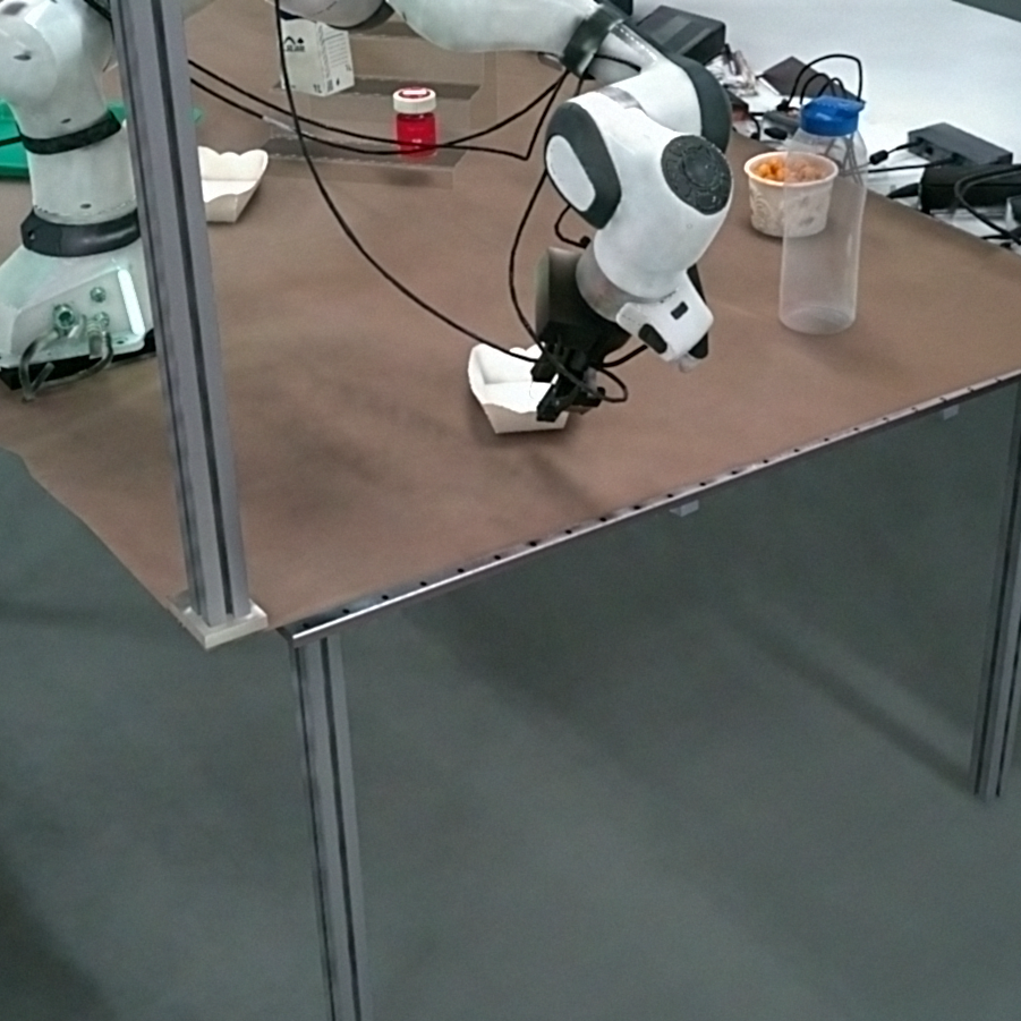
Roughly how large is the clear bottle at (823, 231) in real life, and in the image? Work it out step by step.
Actual span ≈ 22.3 cm
Endpoints: (819, 334), (827, 137)
Span in the image = √((827 − 819)² + (334 − 137)²) = 197 px
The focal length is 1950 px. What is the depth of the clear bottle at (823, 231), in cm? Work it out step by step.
Depth = focal length × actual span / span in the image = 1950 × 22.3 / 197 = 220.7 cm
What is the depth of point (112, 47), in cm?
204.3
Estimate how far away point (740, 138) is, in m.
2.744
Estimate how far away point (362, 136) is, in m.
2.032
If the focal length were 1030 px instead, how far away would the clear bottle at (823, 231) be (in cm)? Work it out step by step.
Depth = focal length × actual span / span in the image = 1030 × 22.3 / 197 = 116.6 cm
